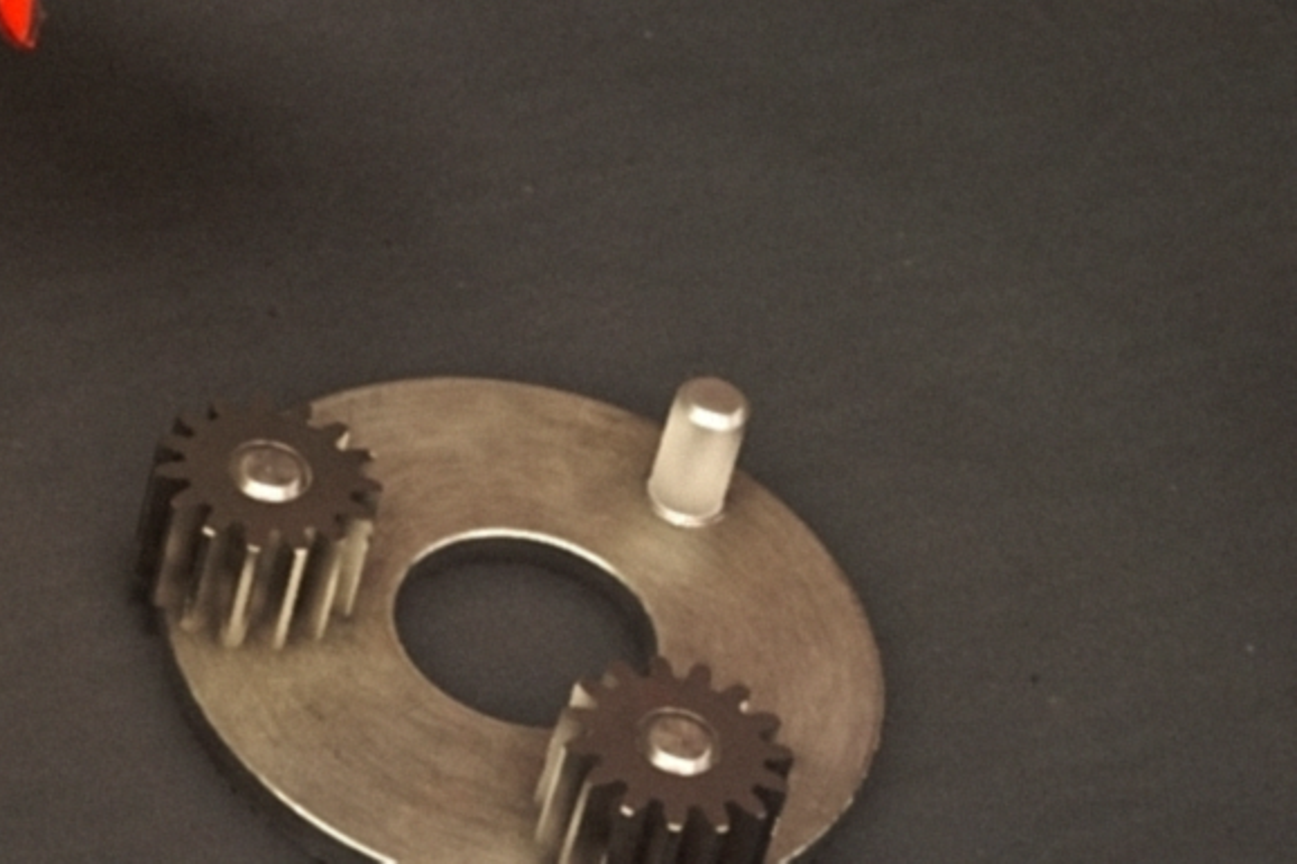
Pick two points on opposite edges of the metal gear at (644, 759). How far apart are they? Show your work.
Physical span: about 4.4 cm
Edge pixels: (547, 759), (793, 759)
Apparent span = 793 - 547 = 246 px
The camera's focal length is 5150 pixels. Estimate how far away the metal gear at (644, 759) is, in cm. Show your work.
Depth = focal length * physical span / apparent span = 5150 * 4.4 / 246 = 92.1 cm
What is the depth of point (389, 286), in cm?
104.3
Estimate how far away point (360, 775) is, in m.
0.923
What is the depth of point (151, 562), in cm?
95.0
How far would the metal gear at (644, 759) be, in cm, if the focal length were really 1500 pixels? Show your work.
Depth = focal length * physical span / apparent span = 1500 * 4.4 / 246 = 26.8 cm
